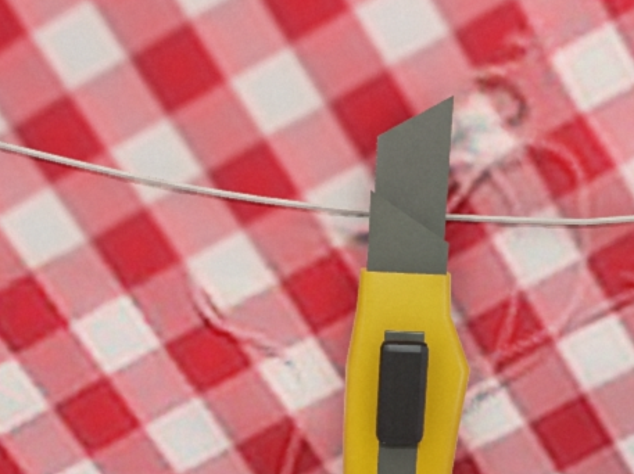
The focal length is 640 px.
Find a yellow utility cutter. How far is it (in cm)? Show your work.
Pixel: (407, 234)
Edge pixels: (344, 411), (461, 417)
Size in the image = sqrt((461 - 344)^2 + (417 - 411)^2) = 117 px
Real size: about 3.0 cm
Distance from the camera = focal length * real size / size in the image = 640 * 3.0 / 117 = 16.4 cm
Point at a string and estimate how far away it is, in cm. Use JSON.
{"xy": [581, 222], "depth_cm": 16.7}
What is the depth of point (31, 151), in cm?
16.4
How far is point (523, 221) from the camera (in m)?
0.167
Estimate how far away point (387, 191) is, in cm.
15.8
